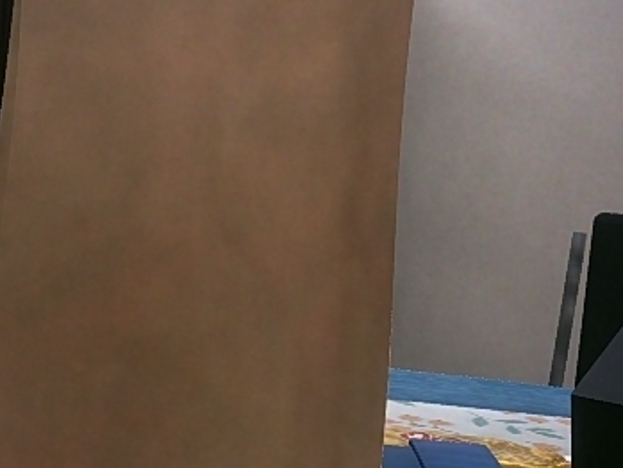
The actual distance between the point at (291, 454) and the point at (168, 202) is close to 0.08 m.
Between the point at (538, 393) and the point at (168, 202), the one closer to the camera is the point at (168, 202).
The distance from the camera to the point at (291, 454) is 0.27 m.
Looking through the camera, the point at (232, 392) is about 0.26 m away.
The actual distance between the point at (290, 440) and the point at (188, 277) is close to 0.05 m.
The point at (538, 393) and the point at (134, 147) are 0.74 m apart.
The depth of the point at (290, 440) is 0.27 m.
